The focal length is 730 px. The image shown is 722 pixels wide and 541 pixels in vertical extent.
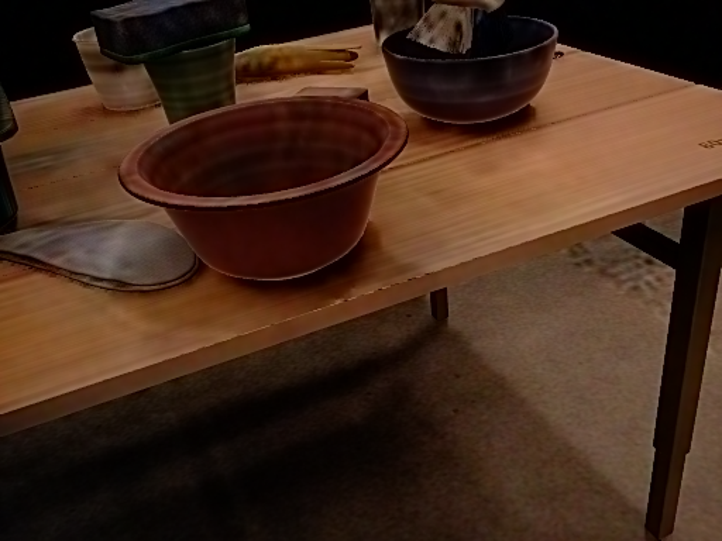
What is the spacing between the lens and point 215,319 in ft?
1.297

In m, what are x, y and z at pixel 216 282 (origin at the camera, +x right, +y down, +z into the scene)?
(-0.085, 0.007, 0.429)

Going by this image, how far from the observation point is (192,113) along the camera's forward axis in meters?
0.608

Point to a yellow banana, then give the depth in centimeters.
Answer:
[341, 55], 77.9 centimeters

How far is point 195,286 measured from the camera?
427mm

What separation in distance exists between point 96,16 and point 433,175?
0.952ft

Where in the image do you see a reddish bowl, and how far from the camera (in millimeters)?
[309, 188], 353 millimeters

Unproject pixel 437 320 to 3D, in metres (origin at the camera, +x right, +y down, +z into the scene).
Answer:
(0.120, 0.078, 1.139)

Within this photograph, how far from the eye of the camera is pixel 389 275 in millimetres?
415

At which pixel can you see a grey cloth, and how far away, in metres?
(114, 259), 0.448 metres

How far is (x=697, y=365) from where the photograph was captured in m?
0.645

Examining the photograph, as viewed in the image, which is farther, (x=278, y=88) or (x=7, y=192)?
(x=278, y=88)

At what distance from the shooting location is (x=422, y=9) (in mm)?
824

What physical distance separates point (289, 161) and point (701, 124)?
31.7 centimetres

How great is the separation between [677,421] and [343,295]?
0.425 meters

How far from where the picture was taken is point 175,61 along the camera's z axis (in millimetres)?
577

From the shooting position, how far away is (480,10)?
571mm

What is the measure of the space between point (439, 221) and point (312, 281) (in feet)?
0.320

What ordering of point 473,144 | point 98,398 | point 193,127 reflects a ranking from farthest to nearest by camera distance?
point 473,144 > point 193,127 > point 98,398

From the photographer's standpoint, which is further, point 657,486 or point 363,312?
point 657,486
